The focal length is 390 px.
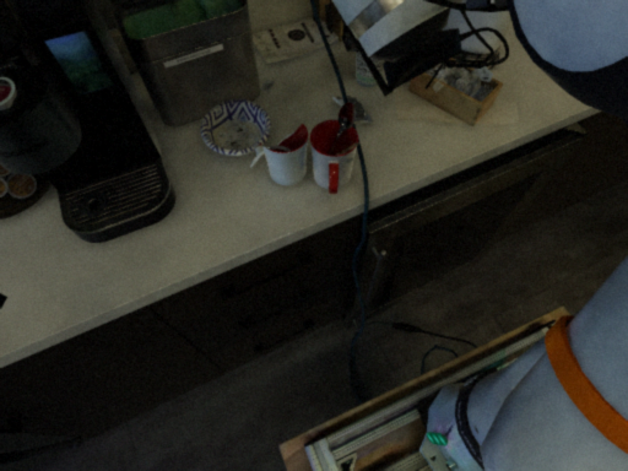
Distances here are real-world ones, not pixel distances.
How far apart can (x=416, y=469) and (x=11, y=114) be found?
0.764m

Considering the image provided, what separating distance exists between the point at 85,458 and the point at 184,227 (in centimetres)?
108.6

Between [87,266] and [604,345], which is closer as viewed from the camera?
[604,345]

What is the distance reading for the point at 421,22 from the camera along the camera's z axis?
1.484 feet

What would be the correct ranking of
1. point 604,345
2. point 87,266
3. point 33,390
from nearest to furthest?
1. point 604,345
2. point 87,266
3. point 33,390

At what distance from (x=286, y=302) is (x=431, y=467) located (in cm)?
54.8

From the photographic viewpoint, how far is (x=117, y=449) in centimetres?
133.8

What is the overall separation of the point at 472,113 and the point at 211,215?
1.953 ft

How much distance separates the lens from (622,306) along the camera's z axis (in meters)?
0.220

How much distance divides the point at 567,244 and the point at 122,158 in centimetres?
175.8

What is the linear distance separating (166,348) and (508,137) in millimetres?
923

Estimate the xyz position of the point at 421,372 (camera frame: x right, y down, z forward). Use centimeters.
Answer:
(39.4, 50.2, 144.6)

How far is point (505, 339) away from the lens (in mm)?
742

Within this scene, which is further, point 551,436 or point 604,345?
point 551,436

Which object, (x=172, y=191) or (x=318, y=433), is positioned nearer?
(x=318, y=433)

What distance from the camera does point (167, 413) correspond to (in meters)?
1.391

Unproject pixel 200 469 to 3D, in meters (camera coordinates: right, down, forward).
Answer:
(-0.377, 0.776, 1.308)

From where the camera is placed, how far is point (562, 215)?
178.1 cm

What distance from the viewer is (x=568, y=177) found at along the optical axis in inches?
51.56

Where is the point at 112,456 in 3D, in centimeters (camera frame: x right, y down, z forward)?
(-68.0, 74.6, 132.7)

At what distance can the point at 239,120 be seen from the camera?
0.888 metres

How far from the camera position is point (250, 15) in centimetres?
98.9

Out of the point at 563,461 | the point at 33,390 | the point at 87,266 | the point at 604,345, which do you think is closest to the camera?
the point at 604,345
